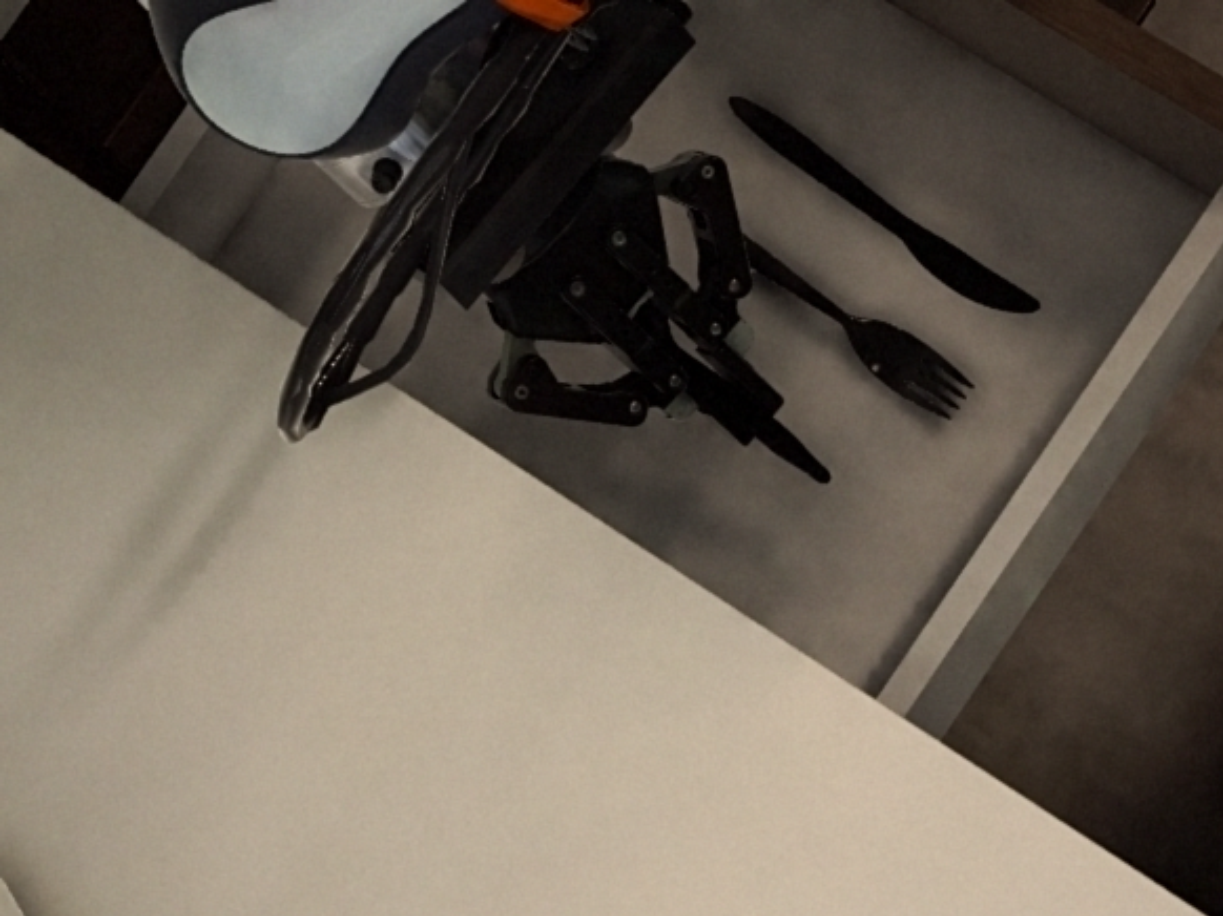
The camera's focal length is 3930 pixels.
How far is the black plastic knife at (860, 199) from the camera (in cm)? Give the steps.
Real size ≈ 15.4 cm
Opposite edges: (729, 106), (1020, 312)
Apparent size = √((1020 − 729)² + (312 − 106)²) = 357 px
Distance = focal length × real size ÷ apparent size = 3930 × 15.4 ÷ 357 = 169.5 cm
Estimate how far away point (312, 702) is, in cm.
149.1
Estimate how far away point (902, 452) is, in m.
1.63
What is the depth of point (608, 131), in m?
1.45
